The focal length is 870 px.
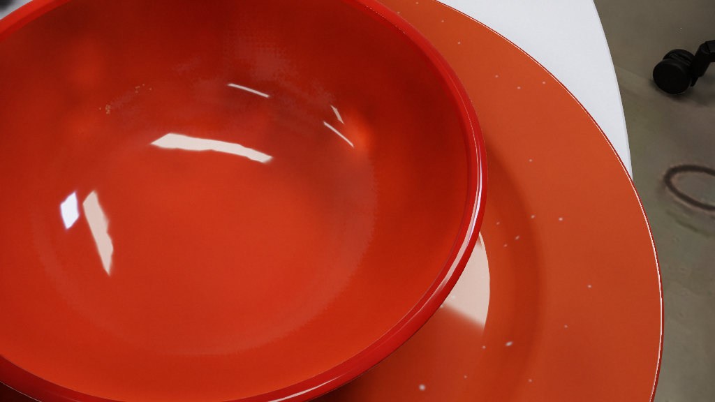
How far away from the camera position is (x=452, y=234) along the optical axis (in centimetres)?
24.1

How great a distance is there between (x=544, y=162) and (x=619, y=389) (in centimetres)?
8.5

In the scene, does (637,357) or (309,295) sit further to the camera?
(309,295)

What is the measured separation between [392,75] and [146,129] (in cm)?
8.9

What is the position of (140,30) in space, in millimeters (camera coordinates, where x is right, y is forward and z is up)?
(-74, 296, 58)

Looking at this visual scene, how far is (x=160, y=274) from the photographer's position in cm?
27.9

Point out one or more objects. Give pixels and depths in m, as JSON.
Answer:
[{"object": "office chair", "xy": [678, 62], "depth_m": 1.322}]

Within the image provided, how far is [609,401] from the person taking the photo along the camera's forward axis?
0.813 ft

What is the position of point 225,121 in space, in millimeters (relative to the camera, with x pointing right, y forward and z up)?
(-47, 310, 28)

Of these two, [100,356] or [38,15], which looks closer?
[100,356]

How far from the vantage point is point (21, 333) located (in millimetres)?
237

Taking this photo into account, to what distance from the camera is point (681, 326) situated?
112.7cm

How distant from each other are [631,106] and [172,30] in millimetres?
1158

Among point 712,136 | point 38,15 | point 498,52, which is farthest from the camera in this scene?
point 712,136

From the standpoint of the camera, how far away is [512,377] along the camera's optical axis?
26.0 centimetres

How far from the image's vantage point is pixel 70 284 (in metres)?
0.269

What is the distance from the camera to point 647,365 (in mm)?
253

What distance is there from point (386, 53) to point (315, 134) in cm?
4.0
